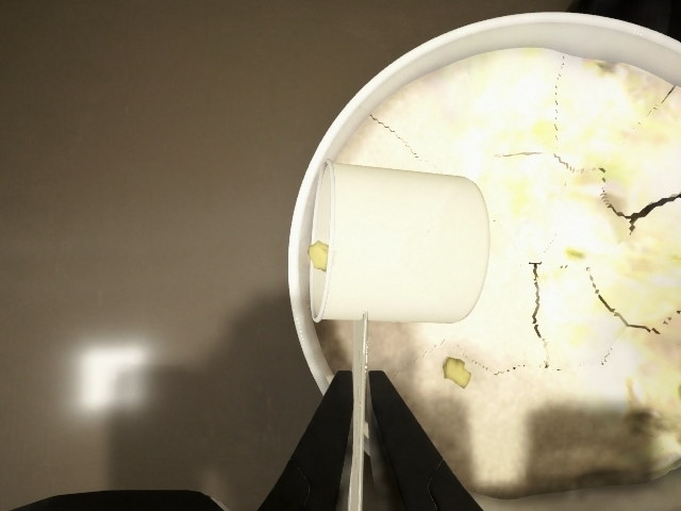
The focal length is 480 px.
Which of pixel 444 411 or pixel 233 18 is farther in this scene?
pixel 233 18

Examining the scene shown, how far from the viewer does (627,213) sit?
0.171 m

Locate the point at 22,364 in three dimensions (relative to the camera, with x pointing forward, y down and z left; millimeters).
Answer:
(223, 51, 149)

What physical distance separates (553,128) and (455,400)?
100 mm

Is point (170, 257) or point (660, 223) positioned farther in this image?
point (170, 257)

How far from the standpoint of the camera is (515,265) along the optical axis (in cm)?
16.6

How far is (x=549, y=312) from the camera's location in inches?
6.58

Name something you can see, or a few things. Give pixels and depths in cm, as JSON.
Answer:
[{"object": "powder", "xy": [450, 122], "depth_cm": 16.9}, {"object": "white plastic scoop", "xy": [426, 224], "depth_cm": 12.2}, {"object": "white bowl", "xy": [602, 45], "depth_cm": 16.3}]

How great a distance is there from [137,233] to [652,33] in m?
0.220

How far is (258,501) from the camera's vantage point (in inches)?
8.25

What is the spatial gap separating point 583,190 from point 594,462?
9.4 centimetres

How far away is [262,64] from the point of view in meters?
0.234

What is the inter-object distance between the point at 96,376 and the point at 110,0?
0.617ft

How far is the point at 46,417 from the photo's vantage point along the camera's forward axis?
0.220 m

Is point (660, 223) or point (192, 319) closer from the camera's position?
point (660, 223)

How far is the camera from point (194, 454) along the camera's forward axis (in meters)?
0.214

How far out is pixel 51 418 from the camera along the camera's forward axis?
220 millimetres

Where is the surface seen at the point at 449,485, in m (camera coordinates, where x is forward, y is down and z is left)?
(0.087, 0.042, -0.020)
